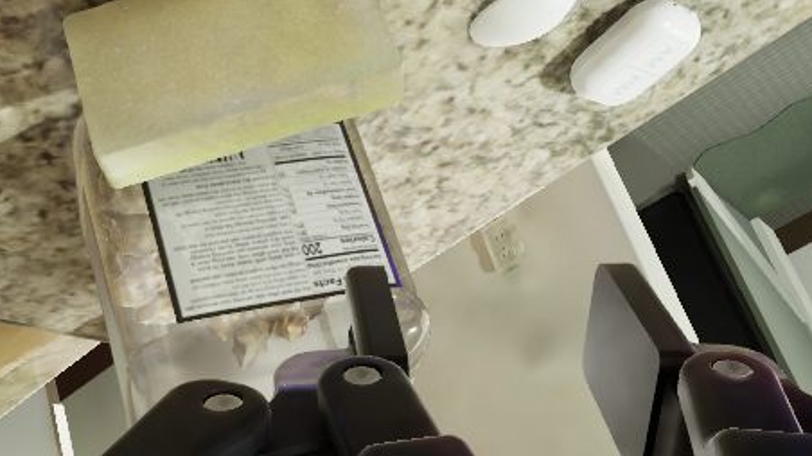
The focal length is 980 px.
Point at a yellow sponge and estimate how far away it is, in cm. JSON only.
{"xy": [275, 52], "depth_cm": 35.3}
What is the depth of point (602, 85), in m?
0.476
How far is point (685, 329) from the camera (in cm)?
179.1
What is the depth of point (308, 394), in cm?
13.4
